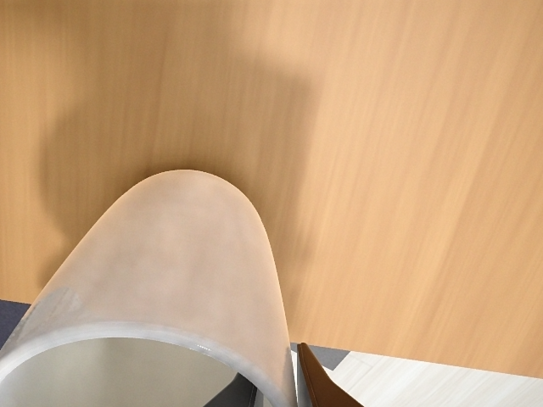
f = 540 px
- sensor-to-point (74,326) distance: 4.6 inches.
- depth reading for point (96,32): 7.7 inches.
- nearer item, point (383,22) vs point (369,294): Point (383,22).
- camera depth of point (329,250): 9.5 inches.
- Euclidean distance point (329,250) to point (96,32): 5.1 inches.
- depth at point (339,122): 8.4 inches.
- measured depth of point (478,96): 8.2 inches.
